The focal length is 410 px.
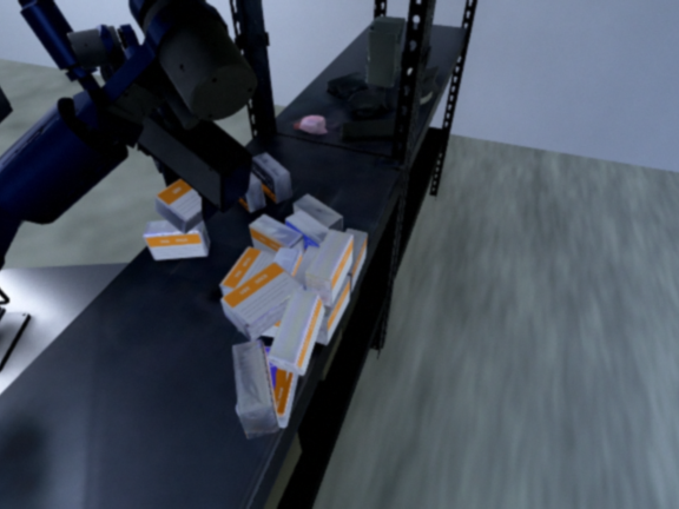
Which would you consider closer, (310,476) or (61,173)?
(61,173)

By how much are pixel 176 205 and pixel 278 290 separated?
18.9 cm

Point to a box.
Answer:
[289, 338]

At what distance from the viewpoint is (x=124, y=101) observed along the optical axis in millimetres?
305

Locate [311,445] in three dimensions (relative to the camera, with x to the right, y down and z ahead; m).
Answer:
(-0.058, 0.395, 0.849)

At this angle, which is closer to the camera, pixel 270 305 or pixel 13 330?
pixel 270 305

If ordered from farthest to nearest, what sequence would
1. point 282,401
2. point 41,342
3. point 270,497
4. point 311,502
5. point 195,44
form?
point 41,342, point 311,502, point 270,497, point 282,401, point 195,44

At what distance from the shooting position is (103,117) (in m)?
0.303

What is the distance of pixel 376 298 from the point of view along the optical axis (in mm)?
1119

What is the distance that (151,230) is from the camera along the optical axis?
0.638 meters

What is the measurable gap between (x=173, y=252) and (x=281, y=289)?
252 mm

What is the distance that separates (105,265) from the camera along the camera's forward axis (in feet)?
3.903

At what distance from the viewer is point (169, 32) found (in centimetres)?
27.7

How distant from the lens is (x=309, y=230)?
25.11 inches

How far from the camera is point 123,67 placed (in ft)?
0.976

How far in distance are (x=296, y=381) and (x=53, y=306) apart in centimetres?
90.6

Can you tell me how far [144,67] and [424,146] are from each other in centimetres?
148.4

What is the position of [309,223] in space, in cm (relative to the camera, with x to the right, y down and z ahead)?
(-4.8, -4.9, 64.9)

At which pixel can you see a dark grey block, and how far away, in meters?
(387,43), 1.032 meters
